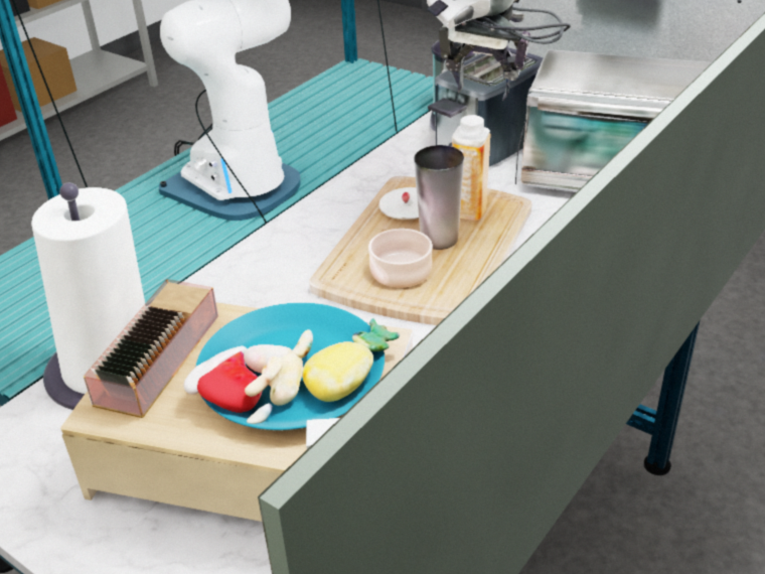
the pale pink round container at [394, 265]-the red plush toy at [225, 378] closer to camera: The red plush toy.
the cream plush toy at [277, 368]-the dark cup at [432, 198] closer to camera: The cream plush toy.
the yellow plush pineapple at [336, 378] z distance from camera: 116.0 centimeters.
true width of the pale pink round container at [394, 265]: 10.6 centimeters.
